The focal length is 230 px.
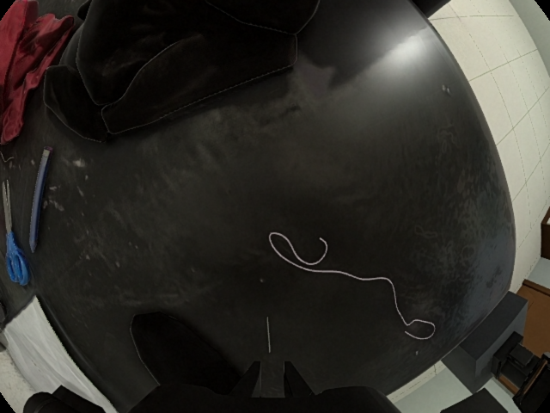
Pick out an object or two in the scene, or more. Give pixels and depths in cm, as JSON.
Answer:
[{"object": "blue handled scissors", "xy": [25, 274], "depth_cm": 13.7}, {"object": "dark blue pen", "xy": [33, 240], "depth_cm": 13.7}]

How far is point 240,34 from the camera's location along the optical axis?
0.406ft

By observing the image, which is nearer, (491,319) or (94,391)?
(94,391)

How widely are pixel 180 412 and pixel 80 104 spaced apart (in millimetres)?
205

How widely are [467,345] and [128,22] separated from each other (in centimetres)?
54.1

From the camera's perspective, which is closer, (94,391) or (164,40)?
(164,40)

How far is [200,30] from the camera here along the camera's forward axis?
0.392ft

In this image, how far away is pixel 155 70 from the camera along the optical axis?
0.12 meters

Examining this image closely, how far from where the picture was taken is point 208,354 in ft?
0.50

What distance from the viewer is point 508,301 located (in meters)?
0.21

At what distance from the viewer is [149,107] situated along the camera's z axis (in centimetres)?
12.4

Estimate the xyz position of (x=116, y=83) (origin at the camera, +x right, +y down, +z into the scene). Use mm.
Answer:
(-109, -84, 115)

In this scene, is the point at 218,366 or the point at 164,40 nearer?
the point at 164,40

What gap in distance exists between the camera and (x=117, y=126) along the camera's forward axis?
126mm

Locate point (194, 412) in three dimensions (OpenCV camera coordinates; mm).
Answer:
(-11, 29, 21)

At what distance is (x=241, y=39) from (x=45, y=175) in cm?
21.3

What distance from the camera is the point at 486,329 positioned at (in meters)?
0.21

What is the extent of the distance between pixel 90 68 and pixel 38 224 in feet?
0.53
